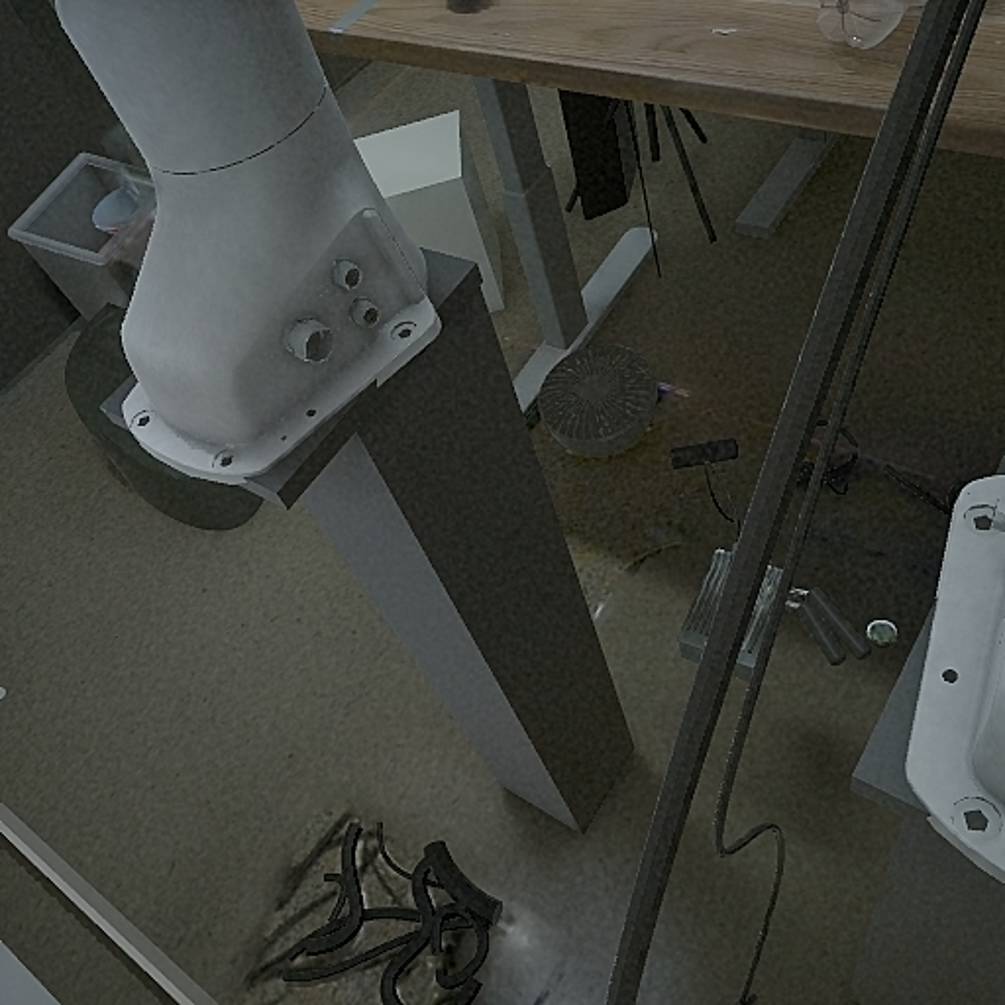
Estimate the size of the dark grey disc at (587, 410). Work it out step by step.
Physical size ≈ 21.3 cm
Edges: (557, 441), (641, 357)
Size in the image = √((641 − 557)² + (441 − 357)²) = 119 px
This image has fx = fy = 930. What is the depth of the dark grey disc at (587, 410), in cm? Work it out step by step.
Depth = focal length × physical size ÷ size in the image = 930 × 21.3 ÷ 119 = 166.5 cm
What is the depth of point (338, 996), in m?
1.211
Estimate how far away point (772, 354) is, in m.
1.671
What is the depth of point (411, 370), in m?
0.611
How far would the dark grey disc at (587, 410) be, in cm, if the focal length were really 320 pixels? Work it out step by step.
Depth = focal length × physical size ÷ size in the image = 320 × 21.3 ÷ 119 = 57.3 cm
